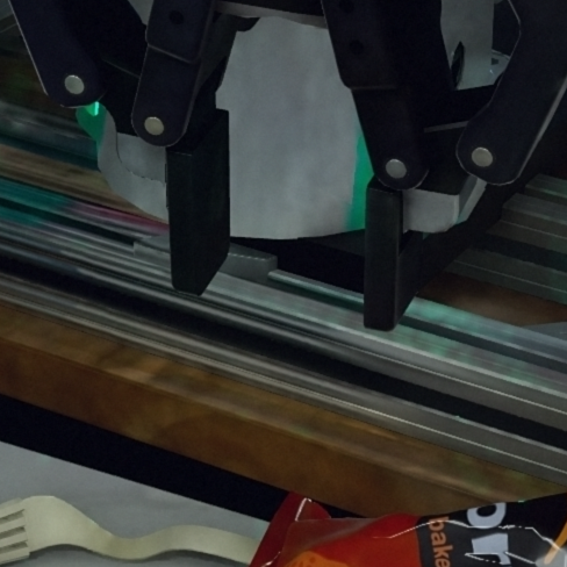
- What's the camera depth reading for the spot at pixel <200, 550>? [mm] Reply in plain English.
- It's about 782 mm away.
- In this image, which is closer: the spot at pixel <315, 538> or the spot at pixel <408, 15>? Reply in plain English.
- The spot at pixel <408, 15> is closer to the camera.
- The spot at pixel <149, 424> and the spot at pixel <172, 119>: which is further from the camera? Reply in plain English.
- The spot at pixel <149, 424>, I'd say.
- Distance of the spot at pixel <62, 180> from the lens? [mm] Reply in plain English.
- Estimated at 1138 mm.
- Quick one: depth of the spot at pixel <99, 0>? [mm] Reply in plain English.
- 526 mm.
